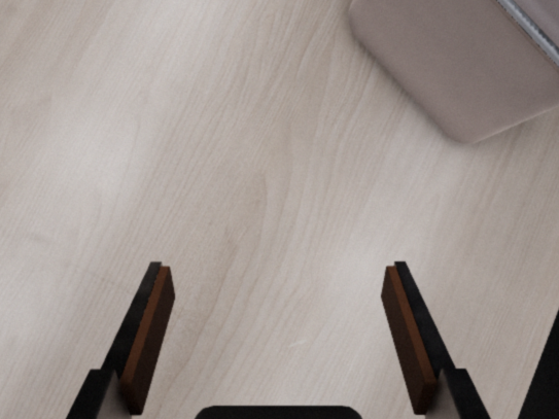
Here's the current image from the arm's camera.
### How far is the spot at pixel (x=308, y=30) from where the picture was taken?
336 mm

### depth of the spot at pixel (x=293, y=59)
332 mm

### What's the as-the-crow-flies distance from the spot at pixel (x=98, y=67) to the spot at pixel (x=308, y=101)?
157 mm

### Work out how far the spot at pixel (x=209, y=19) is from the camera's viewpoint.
328 mm

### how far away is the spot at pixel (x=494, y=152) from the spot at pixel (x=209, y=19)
246 mm

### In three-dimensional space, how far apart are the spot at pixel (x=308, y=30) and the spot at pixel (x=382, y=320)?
230 mm

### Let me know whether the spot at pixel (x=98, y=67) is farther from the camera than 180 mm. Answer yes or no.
Yes

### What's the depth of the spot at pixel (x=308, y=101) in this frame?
329 mm

